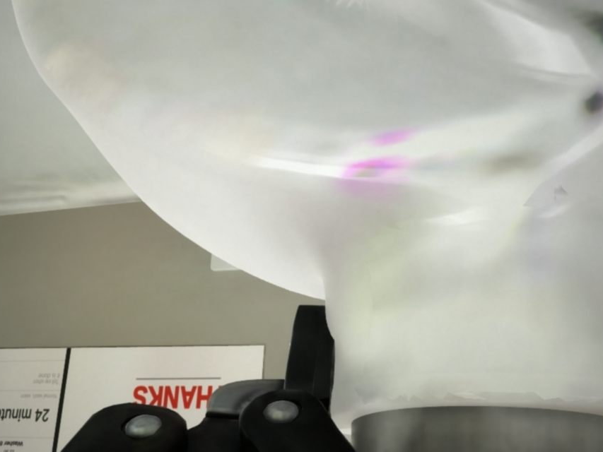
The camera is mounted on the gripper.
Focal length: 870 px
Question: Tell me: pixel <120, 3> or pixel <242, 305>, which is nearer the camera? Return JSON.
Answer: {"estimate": "pixel <120, 3>"}

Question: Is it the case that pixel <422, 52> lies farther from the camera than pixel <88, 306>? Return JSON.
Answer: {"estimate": false}

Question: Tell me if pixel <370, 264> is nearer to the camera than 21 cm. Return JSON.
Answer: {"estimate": true}

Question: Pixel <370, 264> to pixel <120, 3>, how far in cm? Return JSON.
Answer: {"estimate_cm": 6.6}

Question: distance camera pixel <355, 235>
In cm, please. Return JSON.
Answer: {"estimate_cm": 14.4}

